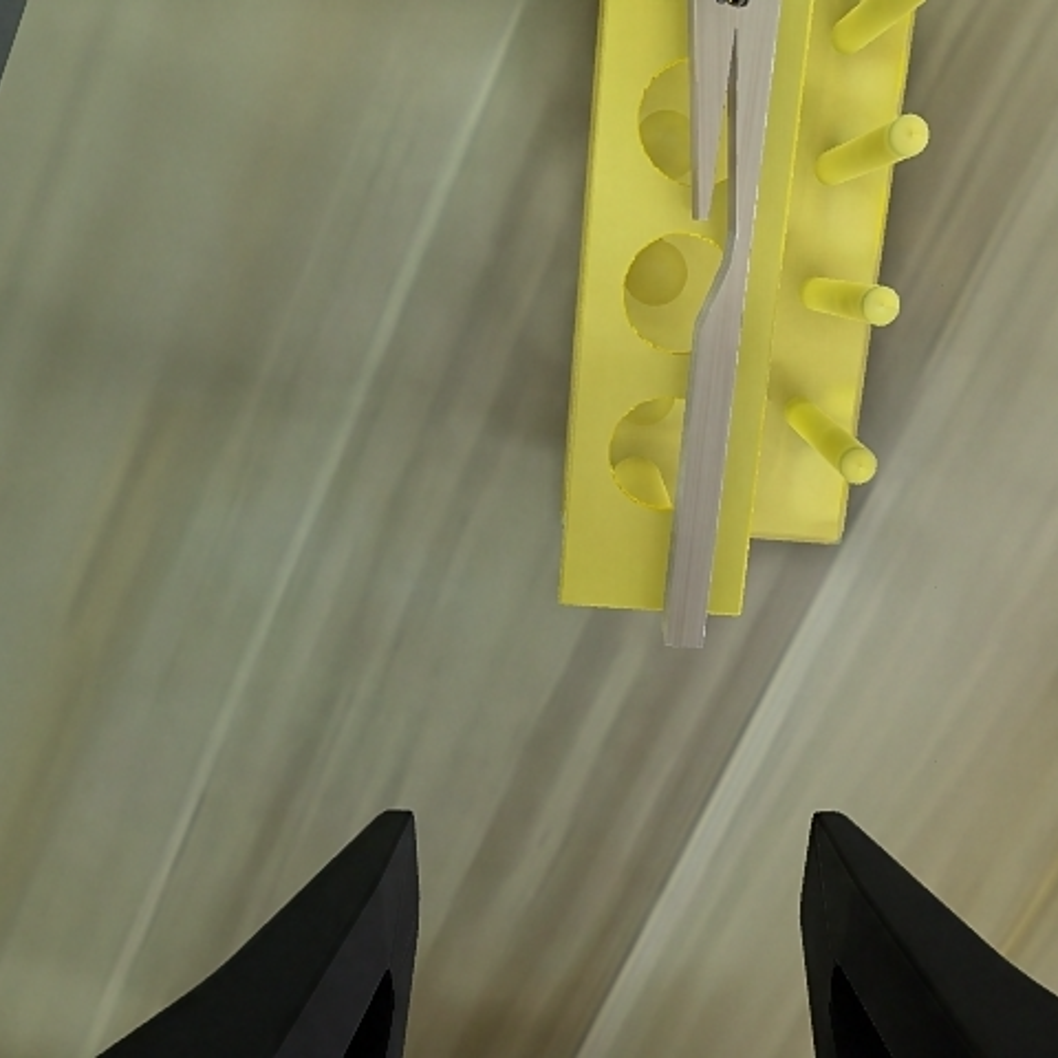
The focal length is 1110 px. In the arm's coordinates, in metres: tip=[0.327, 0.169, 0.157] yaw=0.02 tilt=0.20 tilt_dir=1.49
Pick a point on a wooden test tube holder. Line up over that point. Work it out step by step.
Wooden test tube holder: pixel (730, 31)
Where the gripper would land: (594, 542)
Gap right in the picture ~ 0.021 m
Gap up in the picture ~ 0.096 m
Picture right, in the arm's axes = (cos(yaw), sin(yaw)) = (cos(0.02), sin(0.02)) = (1.000, 0.020)
Picture up, in the arm's axes = (-sin(yaw), cos(yaw)) = (-0.020, 1.000)
Move = gap right * picture right + gap up * picture up = 0.021 * (1.000, 0.020) + 0.096 * (-0.020, 1.000) = (0.019, 0.096) m
Goal = tip + move = (0.327, 0.169) + (0.019, 0.096) = (0.346, 0.265) m
Distance to move = sqrt(0.019**2 + 0.096**2) = 0.098 m
Lined up to begin with (within 0.02 m)? 0.098 >= 0.02, so no
